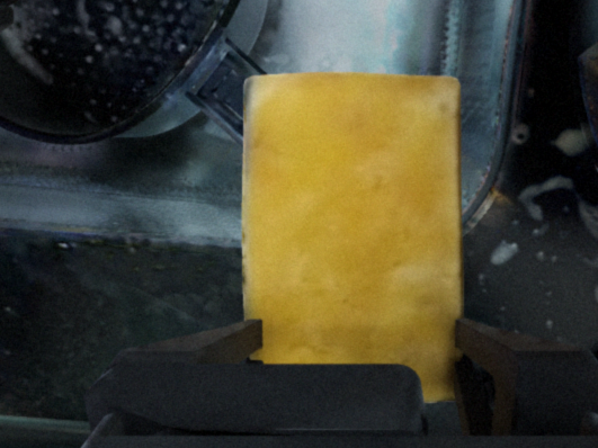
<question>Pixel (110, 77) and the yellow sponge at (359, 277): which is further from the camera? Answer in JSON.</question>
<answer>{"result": "pixel (110, 77)"}</answer>
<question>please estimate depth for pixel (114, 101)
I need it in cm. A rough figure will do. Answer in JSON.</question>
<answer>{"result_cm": 43}</answer>
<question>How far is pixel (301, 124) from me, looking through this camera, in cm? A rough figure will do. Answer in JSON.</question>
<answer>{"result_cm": 17}</answer>
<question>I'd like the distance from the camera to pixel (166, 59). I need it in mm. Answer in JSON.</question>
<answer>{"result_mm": 417}</answer>
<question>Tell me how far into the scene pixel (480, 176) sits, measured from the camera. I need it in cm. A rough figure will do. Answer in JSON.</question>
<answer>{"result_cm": 28}</answer>
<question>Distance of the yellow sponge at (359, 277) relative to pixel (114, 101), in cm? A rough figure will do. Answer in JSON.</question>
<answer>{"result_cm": 32}</answer>
